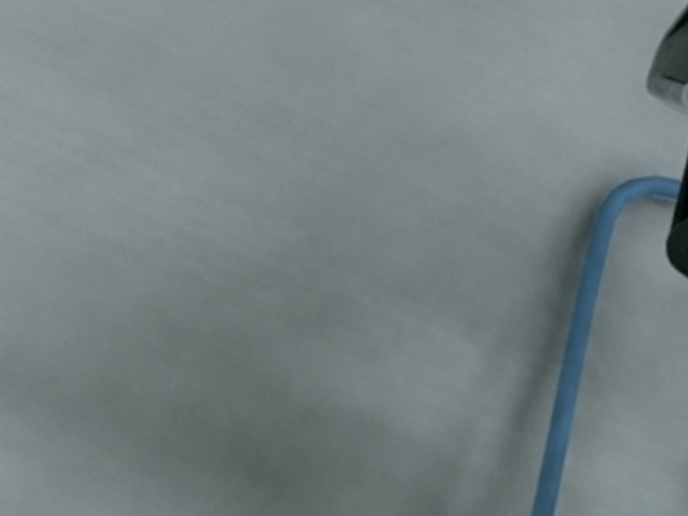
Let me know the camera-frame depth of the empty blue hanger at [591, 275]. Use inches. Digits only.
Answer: 19.0
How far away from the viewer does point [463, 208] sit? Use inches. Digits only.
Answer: 19.1
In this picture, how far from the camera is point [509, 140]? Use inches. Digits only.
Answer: 19.6
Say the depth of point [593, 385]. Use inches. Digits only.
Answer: 19.0
